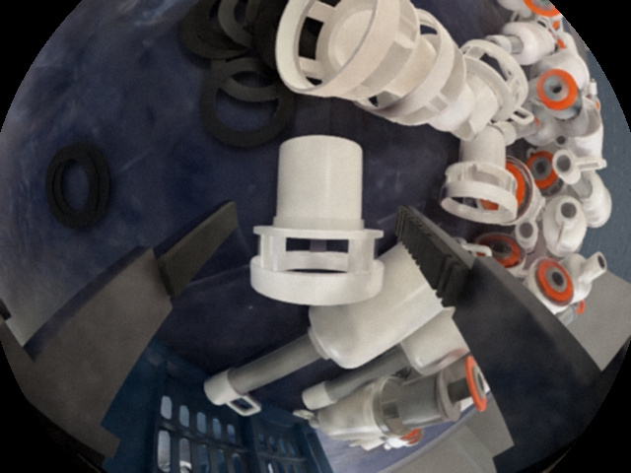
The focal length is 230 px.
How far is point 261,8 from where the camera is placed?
90 millimetres

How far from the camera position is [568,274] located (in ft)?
0.56

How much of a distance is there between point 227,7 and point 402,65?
0.12 metres

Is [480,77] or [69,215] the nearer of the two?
[69,215]

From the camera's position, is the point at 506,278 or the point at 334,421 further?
the point at 334,421

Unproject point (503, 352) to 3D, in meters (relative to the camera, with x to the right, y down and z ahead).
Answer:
(0.037, 0.023, 0.030)

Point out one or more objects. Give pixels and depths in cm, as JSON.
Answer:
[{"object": "stacked rubber ring", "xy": [265, 94], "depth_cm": 13.3}, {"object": "white plastic fitting", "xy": [325, 189], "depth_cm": 11.4}]

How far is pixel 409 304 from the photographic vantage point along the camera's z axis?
15.0 centimetres

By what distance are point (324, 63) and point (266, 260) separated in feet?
0.43

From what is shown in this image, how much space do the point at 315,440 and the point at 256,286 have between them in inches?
13.80

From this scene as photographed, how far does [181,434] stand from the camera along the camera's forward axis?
0.12m

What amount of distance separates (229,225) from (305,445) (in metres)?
0.33

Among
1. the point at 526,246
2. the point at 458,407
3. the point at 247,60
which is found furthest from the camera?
the point at 526,246

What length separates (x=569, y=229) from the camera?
0.499 ft

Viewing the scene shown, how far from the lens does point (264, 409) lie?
0.747ft

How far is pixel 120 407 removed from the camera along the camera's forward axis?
0.291 ft

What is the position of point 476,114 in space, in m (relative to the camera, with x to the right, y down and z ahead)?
(0.134, -0.101, 0.138)

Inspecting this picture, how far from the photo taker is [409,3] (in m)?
0.06
